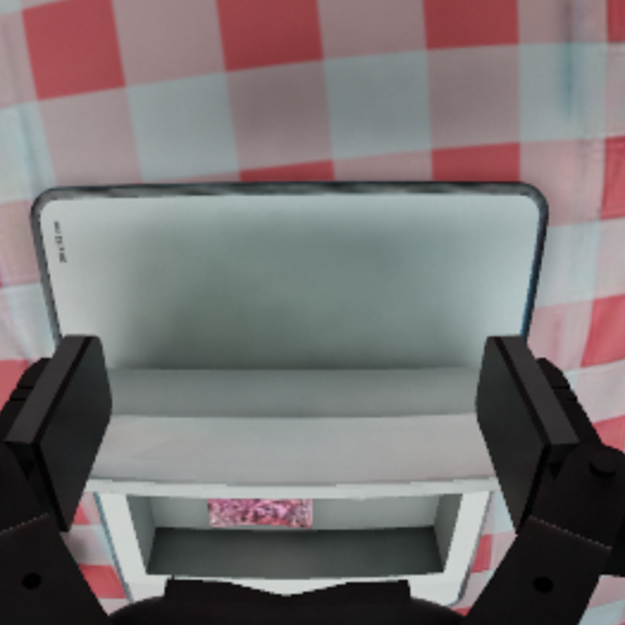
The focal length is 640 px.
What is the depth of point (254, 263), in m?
0.278
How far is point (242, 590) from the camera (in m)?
0.073
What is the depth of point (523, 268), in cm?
28.0
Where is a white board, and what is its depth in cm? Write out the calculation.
Pixel: (258, 273)
Opposite edges: (41, 275), (538, 275)
Span in the image = 538 - 41 = 497 px
Actual span: about 22.9 cm
Depth = focal length * actual span / span in the image = 640 * 22.9 / 497 = 29.5 cm
